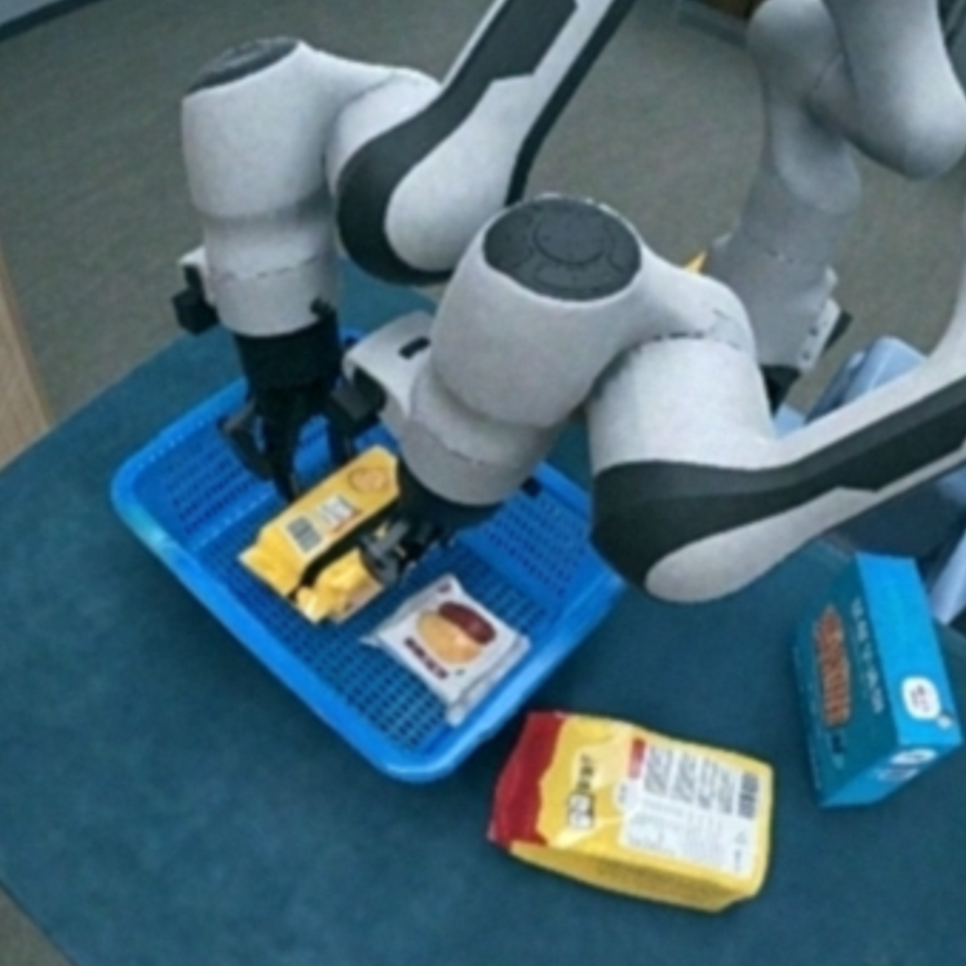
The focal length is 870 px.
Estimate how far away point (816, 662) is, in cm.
71.0
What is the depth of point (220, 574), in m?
0.676
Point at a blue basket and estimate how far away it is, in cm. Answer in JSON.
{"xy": [149, 505], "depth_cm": 61.2}
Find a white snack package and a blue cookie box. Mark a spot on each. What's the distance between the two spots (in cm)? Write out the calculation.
White snack package: pixel (463, 631), depth ≈ 65.8 cm
Blue cookie box: pixel (881, 713), depth ≈ 59.8 cm
Difference in the image plane ≈ 31.5 cm
Depth difference = 65.8 - 59.8 = 6.0 cm
Distance = √(difference in the image plane² + depth difference²) = √(31.5² + 6.0²) = 32.1 cm
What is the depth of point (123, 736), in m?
0.580
